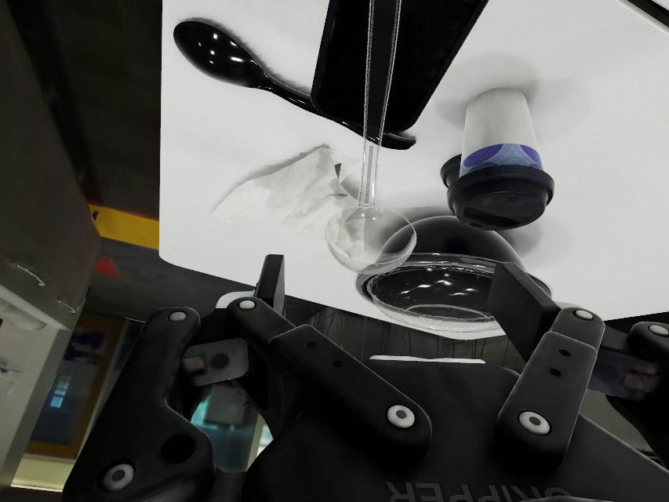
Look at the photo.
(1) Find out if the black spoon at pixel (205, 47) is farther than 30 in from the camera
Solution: nope
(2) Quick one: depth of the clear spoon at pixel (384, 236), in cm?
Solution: around 26.2 cm
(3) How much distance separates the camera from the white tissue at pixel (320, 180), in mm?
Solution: around 480 mm
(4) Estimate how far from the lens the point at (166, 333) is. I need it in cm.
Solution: around 10.1 cm
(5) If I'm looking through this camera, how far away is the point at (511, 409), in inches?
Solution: around 3.1 in
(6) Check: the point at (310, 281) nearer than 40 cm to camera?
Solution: nope
